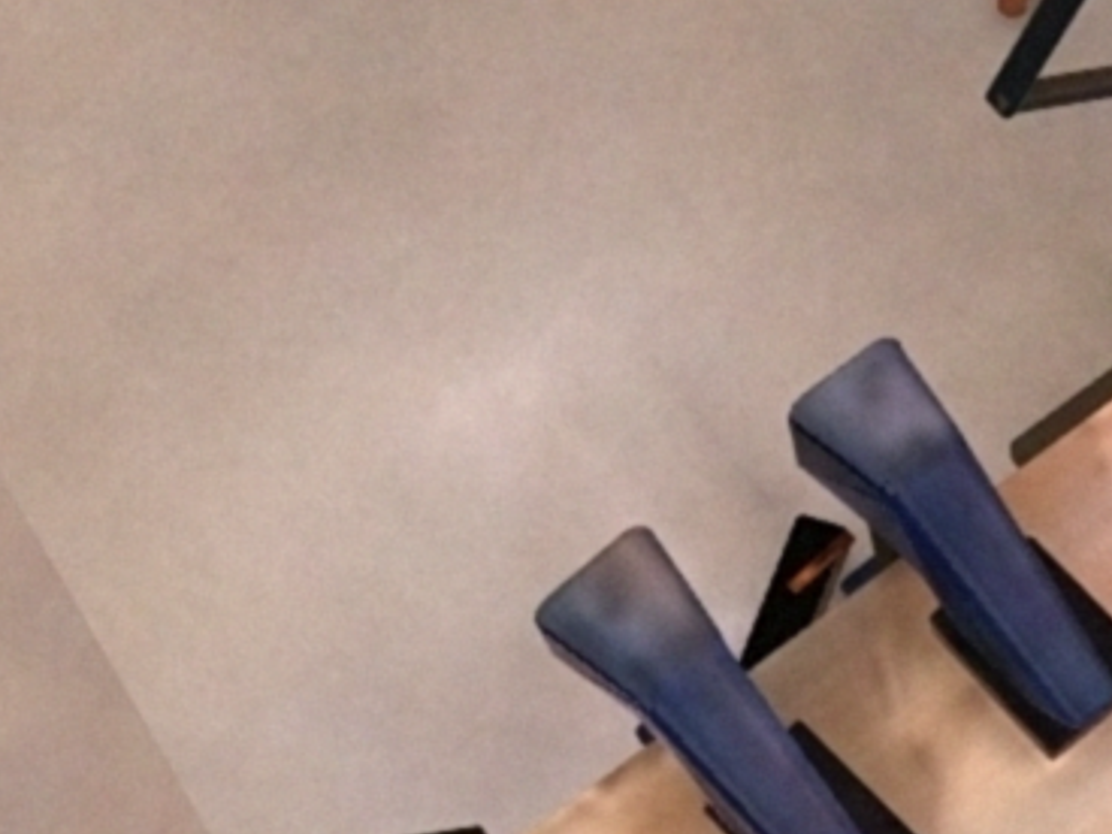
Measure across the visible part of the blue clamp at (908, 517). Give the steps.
True size ~ 7.5 cm
Edge pixels: (806, 390), (1084, 736)
Size in pixels = sqrt((1084 - 806)**2 + (736 - 390)**2) = 444 px
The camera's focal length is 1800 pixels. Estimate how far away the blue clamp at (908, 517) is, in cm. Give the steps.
Depth = focal length * true size / size in pixels = 1800 * 7.5 / 444 = 30.4 cm
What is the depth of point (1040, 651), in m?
0.299
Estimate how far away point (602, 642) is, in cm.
29.7
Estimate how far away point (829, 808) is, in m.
0.299
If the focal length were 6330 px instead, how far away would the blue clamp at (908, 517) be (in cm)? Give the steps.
Depth = focal length * true size / size in pixels = 6330 * 7.5 / 444 = 106.9 cm
